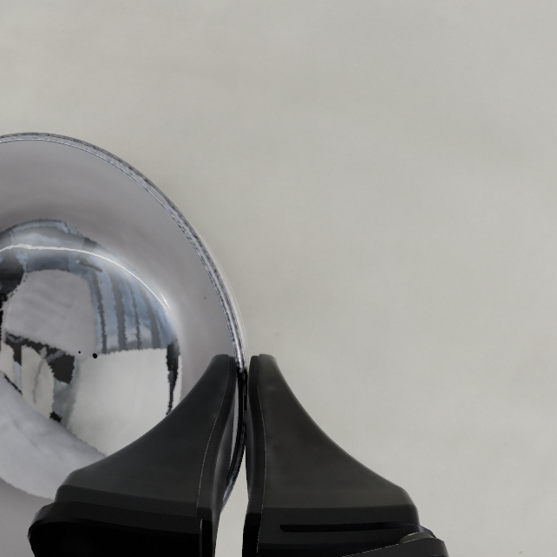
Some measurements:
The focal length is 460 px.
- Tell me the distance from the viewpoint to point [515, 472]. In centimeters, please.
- 18.5 cm
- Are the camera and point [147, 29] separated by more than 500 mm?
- no
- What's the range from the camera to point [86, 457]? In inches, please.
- 6.2 in
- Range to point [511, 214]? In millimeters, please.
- 184 mm
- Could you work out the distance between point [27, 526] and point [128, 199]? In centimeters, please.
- 12.4 cm
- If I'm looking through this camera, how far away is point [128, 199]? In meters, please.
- 0.137 m
